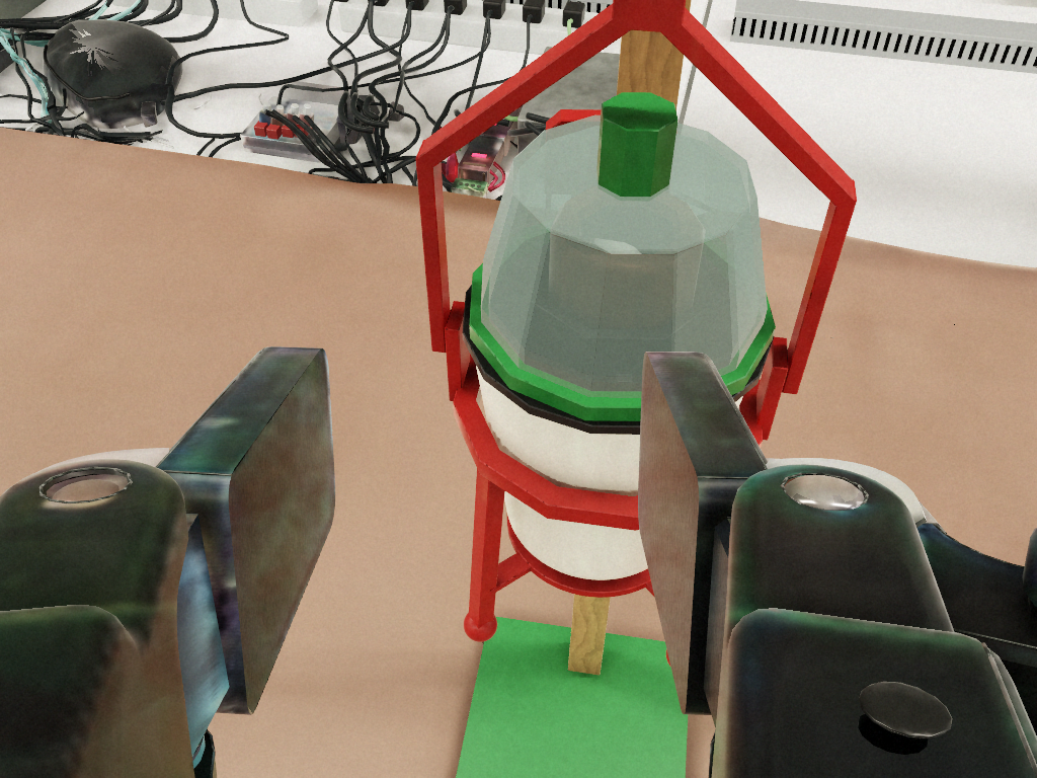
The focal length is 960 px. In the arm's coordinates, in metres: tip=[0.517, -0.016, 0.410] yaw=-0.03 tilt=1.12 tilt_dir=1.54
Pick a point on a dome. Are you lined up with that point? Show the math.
Dome: pixel (610, 267)
Going straight down, the gripper lands: below the picture
Gap right in the picture ~ 0.022 m
Gap up in the picture ~ 0.085 m
Picture right, in the arm's axes = (cos(yaw), sin(yaw)) = (cos(-0.03), sin(-0.03)) = (1.000, -0.030)
Picture up, in the arm's axes = (-sin(yaw), cos(yaw)) = (0.030, 1.000)
Move = gap right * picture right + gap up * picture up = 0.022 * (1.000, -0.030) + 0.085 * (0.030, 1.000) = (0.025, 0.084) m
Goal = tip + move = (0.517, -0.016) + (0.025, 0.084) = (0.542, 0.068) m
Distance to move = sqrt(0.025**2 + 0.084**2) = 0.088 m
Lined up (within 0.02 m)? 0.088 >= 0.02, so no
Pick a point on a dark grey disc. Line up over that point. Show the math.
Dark grey disc: pixel (553, 414)
Going straight down, the gripper lands: below the picture
Gap right in the picture ~ 0.012 m
Gap up in the picture ~ 0.077 m
Picture right, in the arm's axes = (cos(yaw), sin(yaw)) = (cos(-0.03), sin(-0.03)) = (1.000, -0.030)
Picture up, in the arm's axes = (-sin(yaw), cos(yaw)) = (0.030, 1.000)
Move = gap right * picture right + gap up * picture up = 0.012 * (1.000, -0.030) + 0.077 * (0.030, 1.000) = (0.014, 0.077) m
Goal = tip + move = (0.517, -0.016) + (0.014, 0.077) = (0.531, 0.061) m
Distance to move = sqrt(0.014**2 + 0.077**2) = 0.078 m
Lined up before the move (within 0.02 m)? 0.078 >= 0.02, so no
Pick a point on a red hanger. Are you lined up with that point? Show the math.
Red hanger: pixel (501, 103)
Going straight down, the gripper lands: below the picture
Gap right in the picture ~ 0.000 m
Gap up in the picture ~ 0.114 m
Picture right, in the arm's axes = (cos(yaw), sin(yaw)) = (cos(-0.03), sin(-0.03)) = (1.000, -0.030)
Picture up, in the arm's axes = (-sin(yaw), cos(yaw)) = (0.030, 1.000)
Move = gap right * picture right + gap up * picture up = 0.000 * (1.000, -0.030) + 0.114 * (0.030, 1.000) = (0.003, 0.114) m
Goal = tip + move = (0.517, -0.016) + (0.003, 0.114) = (0.520, 0.098) m
Distance to move = sqrt(0.003**2 + 0.114**2) = 0.114 m
Lined up (within 0.02 m)? 0.114 >= 0.02, so no
